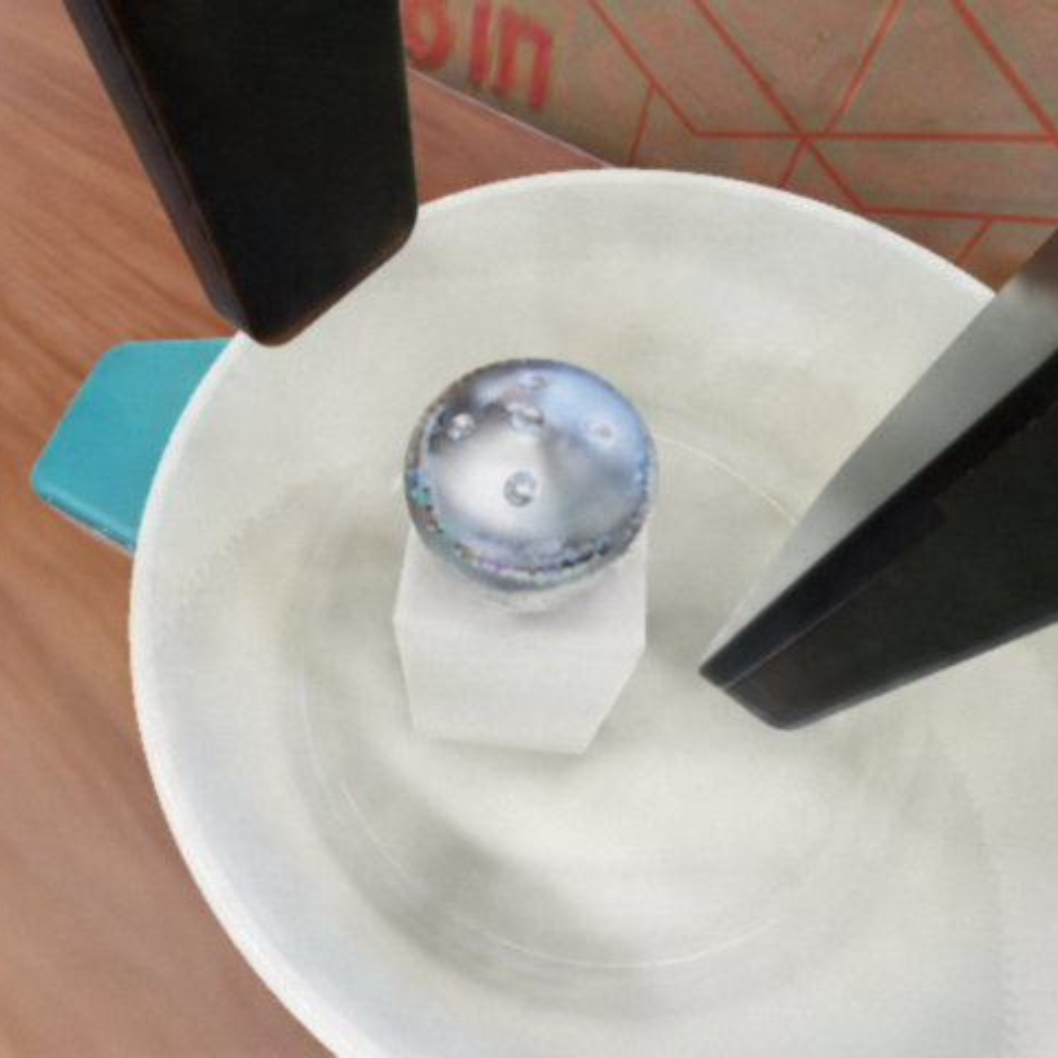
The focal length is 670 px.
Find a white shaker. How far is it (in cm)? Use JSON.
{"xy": [490, 501], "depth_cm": 5.9}
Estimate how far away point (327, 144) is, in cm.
5.3
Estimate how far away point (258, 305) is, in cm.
5.8
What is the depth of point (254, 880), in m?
0.069
